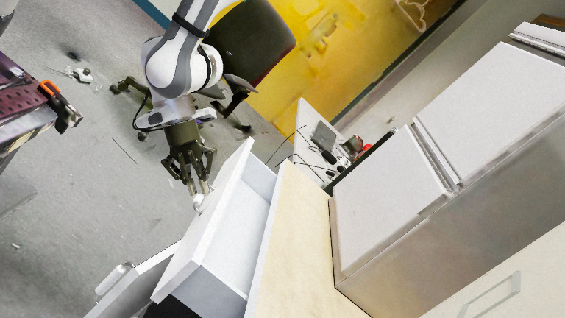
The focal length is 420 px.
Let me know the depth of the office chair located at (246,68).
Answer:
~260.4 centimetres
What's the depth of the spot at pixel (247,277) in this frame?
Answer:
~94.8 centimetres
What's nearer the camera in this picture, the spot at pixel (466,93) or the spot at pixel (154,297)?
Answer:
the spot at pixel (154,297)
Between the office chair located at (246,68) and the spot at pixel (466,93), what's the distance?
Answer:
~177.7 centimetres
